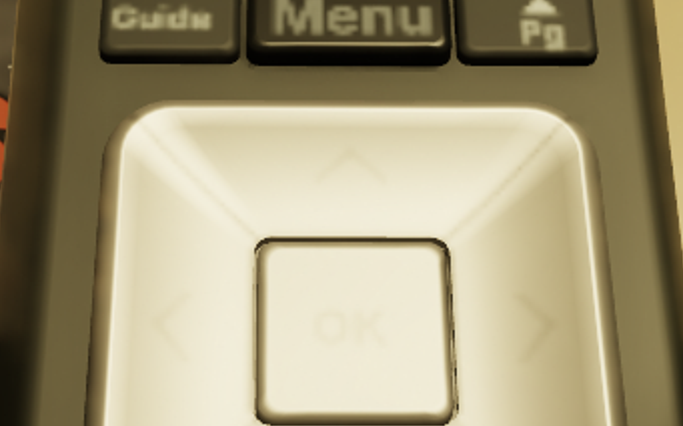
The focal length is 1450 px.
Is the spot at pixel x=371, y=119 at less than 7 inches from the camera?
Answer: Yes
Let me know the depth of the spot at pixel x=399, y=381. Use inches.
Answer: 4
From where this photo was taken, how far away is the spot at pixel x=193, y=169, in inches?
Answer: 4
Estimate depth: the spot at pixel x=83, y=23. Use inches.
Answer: 4
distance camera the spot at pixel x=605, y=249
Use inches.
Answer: 4
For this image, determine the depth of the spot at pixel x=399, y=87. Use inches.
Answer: 4
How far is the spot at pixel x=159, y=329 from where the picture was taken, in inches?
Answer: 4
